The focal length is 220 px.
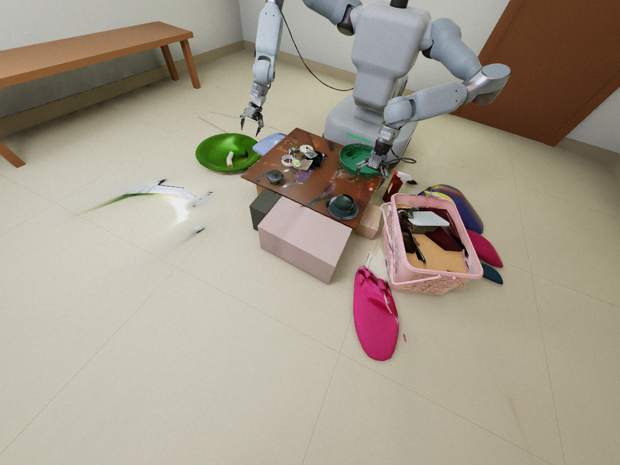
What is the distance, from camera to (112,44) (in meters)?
1.458

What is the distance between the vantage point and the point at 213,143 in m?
1.545

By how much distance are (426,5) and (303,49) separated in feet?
4.049

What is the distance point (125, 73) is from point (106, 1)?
16.73 inches

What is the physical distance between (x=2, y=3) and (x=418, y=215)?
2.504 metres

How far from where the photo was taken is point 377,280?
105.9 centimetres

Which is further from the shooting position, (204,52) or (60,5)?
(204,52)

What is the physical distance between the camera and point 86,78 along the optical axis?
5.405 ft

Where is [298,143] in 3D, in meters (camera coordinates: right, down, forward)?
(-0.073, -0.549, 1.365)

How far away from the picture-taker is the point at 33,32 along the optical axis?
53.36 inches

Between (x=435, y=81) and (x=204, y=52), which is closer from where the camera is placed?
(x=435, y=81)

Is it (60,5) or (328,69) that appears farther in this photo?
(328,69)

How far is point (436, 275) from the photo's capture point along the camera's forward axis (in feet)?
2.850

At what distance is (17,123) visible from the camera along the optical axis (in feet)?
4.739

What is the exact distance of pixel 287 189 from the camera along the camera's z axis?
1.120 metres

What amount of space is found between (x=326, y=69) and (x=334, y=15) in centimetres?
169.2

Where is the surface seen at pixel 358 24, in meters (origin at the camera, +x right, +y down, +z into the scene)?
(0.219, -0.937, 1.000)

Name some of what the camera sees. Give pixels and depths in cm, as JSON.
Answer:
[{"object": "dark grey box", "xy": [264, 200], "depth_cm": 106.4}, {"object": "magenta cloth", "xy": [370, 292], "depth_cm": 98.5}, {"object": "small cardboard carton", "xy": [367, 230], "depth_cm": 116.6}, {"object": "pink plastic basket", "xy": [396, 280], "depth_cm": 98.2}, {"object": "pink carton", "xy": [326, 241], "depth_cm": 95.3}]
